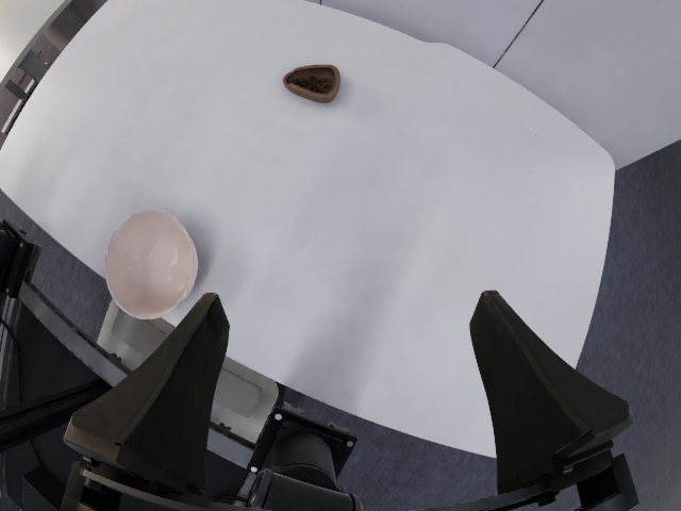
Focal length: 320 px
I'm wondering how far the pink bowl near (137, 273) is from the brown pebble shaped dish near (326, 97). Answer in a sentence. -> Between the brown pebble shaped dish near (326, 97) and the pink bowl near (137, 273), the distance is 401 mm.
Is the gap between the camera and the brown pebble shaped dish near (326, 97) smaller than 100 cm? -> yes
